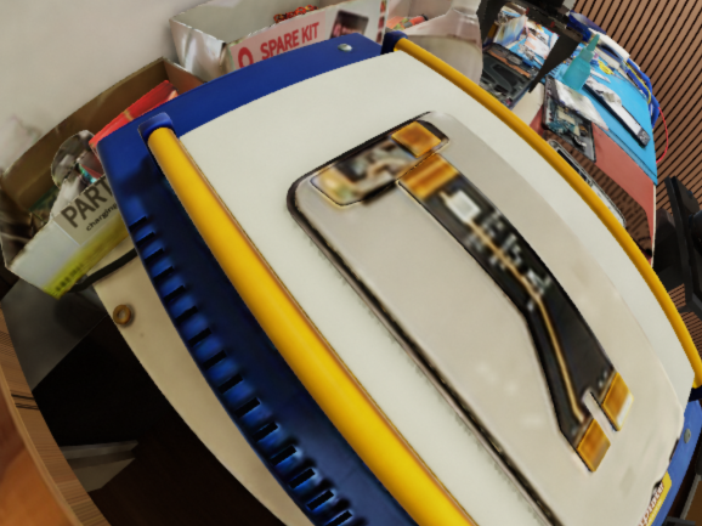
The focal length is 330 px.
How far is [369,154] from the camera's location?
9.2cm

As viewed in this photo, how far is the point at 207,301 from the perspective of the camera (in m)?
0.092

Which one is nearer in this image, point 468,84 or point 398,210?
point 398,210

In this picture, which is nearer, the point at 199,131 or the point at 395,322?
the point at 395,322

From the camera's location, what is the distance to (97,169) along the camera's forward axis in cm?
17.6

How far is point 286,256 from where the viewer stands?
0.259 feet

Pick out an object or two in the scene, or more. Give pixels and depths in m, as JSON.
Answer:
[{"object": "phone screen", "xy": [420, 271], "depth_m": 0.079}, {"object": "blue white machine", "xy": [236, 263], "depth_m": 0.074}]

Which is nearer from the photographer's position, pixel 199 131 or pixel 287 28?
pixel 199 131

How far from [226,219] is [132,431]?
952 mm

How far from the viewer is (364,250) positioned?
0.079m

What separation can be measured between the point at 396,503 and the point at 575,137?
38.9 centimetres

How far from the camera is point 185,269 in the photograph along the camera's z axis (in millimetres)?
95

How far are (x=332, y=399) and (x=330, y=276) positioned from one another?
0.095ft

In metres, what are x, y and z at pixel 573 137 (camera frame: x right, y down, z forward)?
(0.259, -0.140, 0.297)

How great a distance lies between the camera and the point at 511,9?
1.316 ft

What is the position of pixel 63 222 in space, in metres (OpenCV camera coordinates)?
(-0.164, -0.024, 0.135)

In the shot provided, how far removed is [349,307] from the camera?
0.076m

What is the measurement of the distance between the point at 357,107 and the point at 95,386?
1.960 feet
